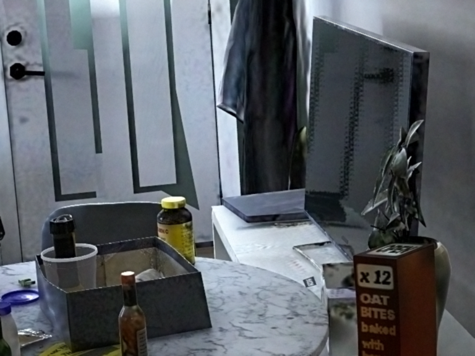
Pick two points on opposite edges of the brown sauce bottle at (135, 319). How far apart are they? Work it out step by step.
Physical span ≈ 4.8 cm
Endpoints: (118, 321), (145, 319)
Apparent span = √((145 - 118)² + (321 - 319)²) = 27 px
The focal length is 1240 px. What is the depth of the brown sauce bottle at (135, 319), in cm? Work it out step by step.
Depth = focal length × physical span / apparent span = 1240 × 4.8 / 27 = 220.4 cm
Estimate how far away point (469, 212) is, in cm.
304.6
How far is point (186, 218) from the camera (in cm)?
282.9
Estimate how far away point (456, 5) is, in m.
2.992
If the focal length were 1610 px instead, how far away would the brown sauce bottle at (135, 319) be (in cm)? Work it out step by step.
Depth = focal length × physical span / apparent span = 1610 × 4.8 / 27 = 286.2 cm
